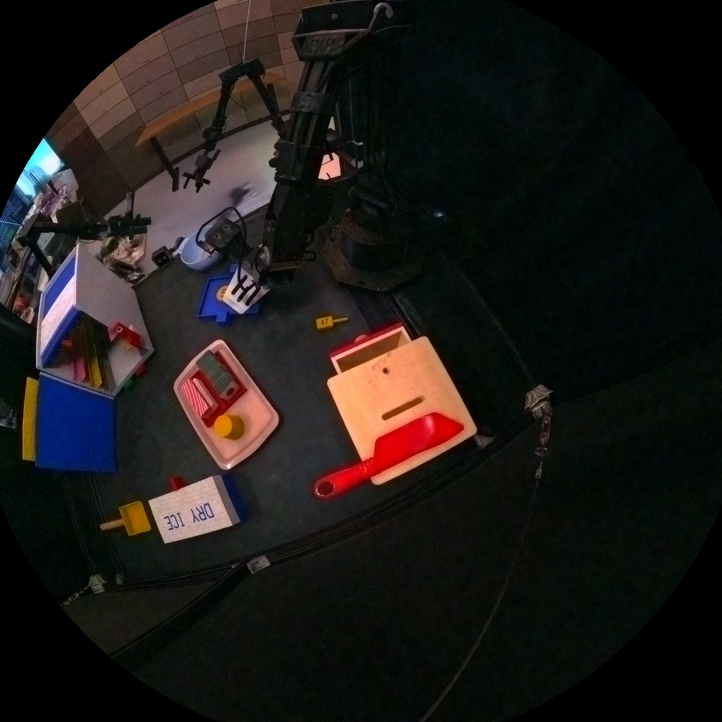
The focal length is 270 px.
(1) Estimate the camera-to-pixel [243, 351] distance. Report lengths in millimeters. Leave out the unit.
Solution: 478
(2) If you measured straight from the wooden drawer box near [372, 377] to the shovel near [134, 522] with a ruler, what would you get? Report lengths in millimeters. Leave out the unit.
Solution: 615
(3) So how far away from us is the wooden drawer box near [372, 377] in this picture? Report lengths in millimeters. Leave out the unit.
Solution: 342
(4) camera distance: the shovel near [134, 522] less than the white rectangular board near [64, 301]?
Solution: No.
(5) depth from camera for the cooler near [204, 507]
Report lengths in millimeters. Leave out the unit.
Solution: 331
